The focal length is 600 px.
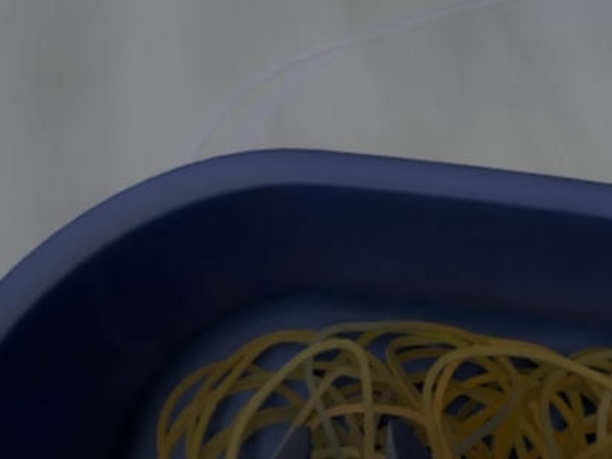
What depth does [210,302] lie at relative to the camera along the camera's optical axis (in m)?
0.132

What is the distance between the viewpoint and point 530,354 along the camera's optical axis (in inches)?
4.84

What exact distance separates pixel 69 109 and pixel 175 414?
94 millimetres

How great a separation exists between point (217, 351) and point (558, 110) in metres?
0.115

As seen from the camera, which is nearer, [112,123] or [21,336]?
[21,336]

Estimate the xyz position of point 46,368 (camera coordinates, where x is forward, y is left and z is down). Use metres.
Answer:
(0.097, 0.040, 0.022)

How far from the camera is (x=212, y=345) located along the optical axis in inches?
5.72

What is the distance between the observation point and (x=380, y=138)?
6.62 inches

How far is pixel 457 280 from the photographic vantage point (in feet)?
0.406

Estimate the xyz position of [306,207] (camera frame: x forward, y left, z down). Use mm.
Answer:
(97, 0, -4)

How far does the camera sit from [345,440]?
0.134 m

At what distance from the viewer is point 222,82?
0.178 meters

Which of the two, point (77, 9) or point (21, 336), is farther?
point (77, 9)

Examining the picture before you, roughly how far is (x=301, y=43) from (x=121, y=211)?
11.0 cm

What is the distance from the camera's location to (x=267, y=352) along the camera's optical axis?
0.474ft

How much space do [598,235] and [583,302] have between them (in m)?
0.038

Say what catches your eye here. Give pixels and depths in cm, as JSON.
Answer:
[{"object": "rubber band", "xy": [291, 362], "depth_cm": 13.1}]
